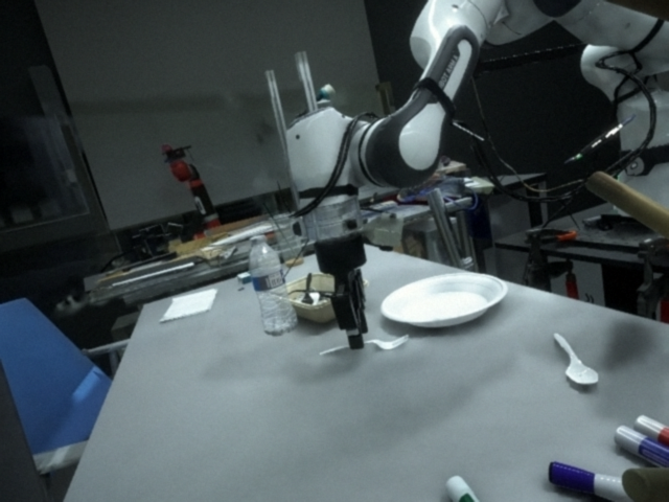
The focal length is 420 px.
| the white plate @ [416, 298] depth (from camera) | 32.7 inches |
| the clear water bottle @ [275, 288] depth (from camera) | 31.0 inches |
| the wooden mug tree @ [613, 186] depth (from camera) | 8.8 inches |
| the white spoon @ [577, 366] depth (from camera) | 19.5 inches |
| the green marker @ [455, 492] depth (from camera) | 13.6 inches |
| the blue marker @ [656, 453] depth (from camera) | 13.3 inches |
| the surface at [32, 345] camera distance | 41.0 inches |
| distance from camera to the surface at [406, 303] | 32.1 inches |
